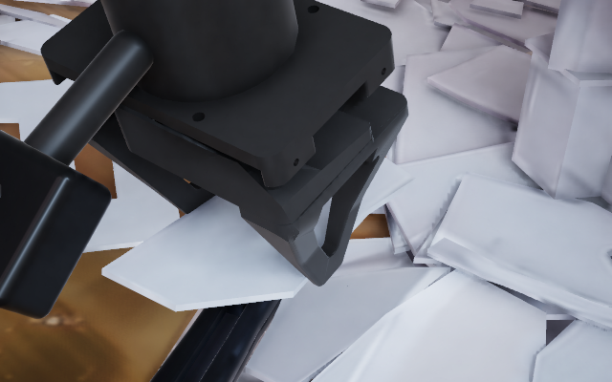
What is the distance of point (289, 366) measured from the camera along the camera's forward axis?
42.4 centimetres

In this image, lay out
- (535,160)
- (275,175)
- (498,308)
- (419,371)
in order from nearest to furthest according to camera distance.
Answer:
(275,175), (419,371), (498,308), (535,160)

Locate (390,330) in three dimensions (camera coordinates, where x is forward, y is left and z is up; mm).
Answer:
(433, -35, -58)

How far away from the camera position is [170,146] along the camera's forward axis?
332 mm

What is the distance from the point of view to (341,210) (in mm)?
375

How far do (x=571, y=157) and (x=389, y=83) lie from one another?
17.5cm

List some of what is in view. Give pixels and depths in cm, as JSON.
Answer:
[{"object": "white foam strip", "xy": [547, 293], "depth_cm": 43.8}]

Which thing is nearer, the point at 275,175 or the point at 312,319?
the point at 275,175

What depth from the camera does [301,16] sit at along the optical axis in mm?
339

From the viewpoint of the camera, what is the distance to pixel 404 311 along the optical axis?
44.2cm

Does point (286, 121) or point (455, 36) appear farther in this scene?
point (455, 36)

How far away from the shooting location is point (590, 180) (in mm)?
493

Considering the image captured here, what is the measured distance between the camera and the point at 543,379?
409 mm

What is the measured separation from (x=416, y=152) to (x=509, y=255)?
4.40 inches

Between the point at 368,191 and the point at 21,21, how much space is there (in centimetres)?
35.9

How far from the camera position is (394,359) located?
42.1 cm

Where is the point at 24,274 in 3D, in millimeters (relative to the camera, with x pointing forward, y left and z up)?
(279, 75, -22)

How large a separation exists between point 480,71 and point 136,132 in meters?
0.326
